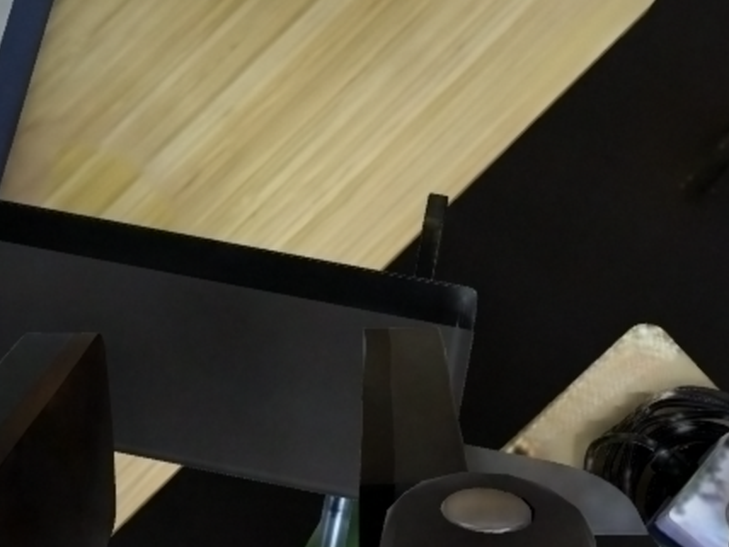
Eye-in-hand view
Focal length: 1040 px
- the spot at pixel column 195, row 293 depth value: 6 inches.
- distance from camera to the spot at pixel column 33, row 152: 29 inches.
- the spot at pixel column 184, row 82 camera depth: 29 inches.
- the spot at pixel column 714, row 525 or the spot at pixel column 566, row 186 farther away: The spot at pixel column 566, row 186.
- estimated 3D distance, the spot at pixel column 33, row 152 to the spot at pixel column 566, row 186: 37 inches.
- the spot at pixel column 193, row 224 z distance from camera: 28 inches.
